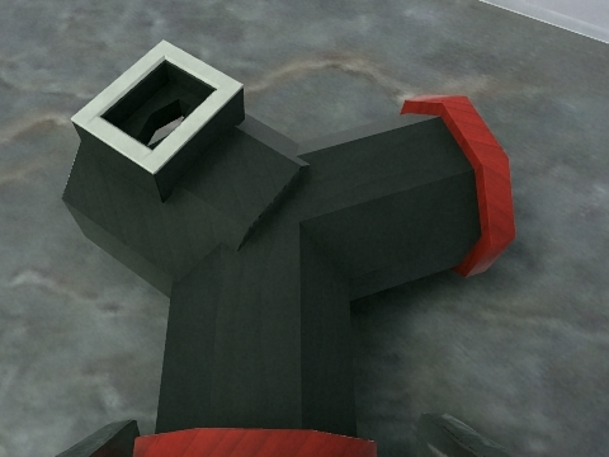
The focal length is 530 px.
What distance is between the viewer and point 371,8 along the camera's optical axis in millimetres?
222

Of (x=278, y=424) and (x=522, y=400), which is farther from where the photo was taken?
(x=522, y=400)

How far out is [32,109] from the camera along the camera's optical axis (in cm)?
18.8

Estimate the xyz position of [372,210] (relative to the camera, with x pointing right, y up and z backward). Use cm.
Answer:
(1.5, 0.4, -12.3)

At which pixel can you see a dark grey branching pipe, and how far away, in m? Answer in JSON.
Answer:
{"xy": [274, 221], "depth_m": 0.118}

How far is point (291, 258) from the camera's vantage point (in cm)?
11.4

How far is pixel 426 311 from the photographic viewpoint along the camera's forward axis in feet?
0.521

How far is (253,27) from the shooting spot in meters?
0.214

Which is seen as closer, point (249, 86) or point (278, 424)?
point (278, 424)

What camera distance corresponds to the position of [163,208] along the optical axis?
11.9 cm

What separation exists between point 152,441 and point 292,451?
0.092 feet

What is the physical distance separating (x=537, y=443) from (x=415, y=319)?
4.3 centimetres

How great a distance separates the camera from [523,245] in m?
0.171

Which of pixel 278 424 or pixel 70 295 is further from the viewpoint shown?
pixel 70 295

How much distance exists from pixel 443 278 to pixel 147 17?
15.4 cm

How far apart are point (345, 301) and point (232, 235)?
0.099 ft

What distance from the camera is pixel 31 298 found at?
0.153m

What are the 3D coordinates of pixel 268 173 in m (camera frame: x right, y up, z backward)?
(-0.008, 0.012, -0.119)
